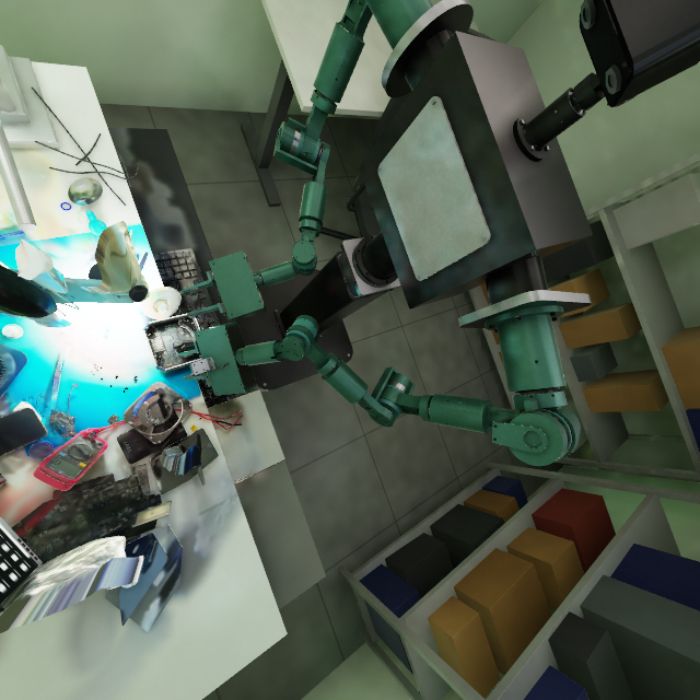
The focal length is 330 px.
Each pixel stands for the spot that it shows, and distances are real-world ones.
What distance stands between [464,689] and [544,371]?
41.35 inches

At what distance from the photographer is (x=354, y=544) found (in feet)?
5.837

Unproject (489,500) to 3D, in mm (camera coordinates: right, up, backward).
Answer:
(820, -885, -1932)

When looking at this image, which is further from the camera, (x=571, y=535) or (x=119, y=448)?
(x=571, y=535)

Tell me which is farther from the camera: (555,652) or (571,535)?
(571,535)

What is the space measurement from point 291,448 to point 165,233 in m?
1.147

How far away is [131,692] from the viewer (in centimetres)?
70.4

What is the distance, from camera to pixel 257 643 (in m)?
0.823

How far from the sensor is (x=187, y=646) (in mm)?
760

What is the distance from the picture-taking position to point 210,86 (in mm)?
1719

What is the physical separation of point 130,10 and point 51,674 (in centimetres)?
210.1

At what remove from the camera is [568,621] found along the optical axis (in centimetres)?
105.4

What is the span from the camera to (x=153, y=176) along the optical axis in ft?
3.525

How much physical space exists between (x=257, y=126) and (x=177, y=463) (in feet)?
6.690

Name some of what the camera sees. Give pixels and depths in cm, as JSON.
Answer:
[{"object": "round grey fan assembly", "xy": [156, 407], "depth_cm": 80.2}, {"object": "red multimeter", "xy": [56, 467], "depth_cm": 63.6}]

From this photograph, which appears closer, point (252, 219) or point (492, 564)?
point (492, 564)

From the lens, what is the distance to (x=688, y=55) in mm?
303

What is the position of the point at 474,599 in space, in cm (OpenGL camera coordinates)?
(48.9, -98.5, -129.4)
